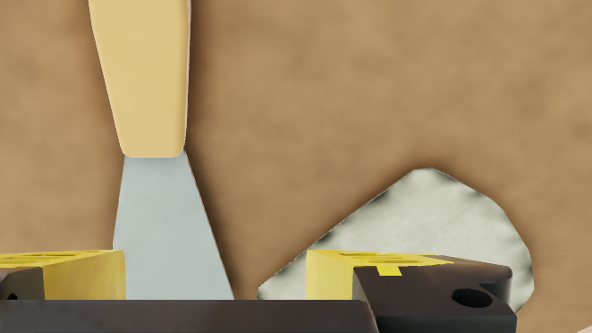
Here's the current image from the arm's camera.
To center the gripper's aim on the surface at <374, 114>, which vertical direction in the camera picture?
For pointing at the surface at <374, 114>, the required shift in the wrist image is up.
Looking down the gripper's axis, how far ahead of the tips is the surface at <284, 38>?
The surface at <284, 38> lies ahead of the gripper tips, along the gripper axis, by 0.064 m.
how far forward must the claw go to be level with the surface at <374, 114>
Along the gripper's pointing direction, the surface at <374, 114> lies ahead of the fingertips by 0.076 m.
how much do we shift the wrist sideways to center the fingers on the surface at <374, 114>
Lining my fingers up with the surface at <374, 114> takes a sideways move of 0.052 m to the right.
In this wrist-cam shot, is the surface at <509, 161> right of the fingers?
yep
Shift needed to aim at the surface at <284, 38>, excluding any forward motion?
The in-plane displacement between the gripper axis and the surface at <284, 38> amounts to 0.020 m to the right and 0.052 m up.
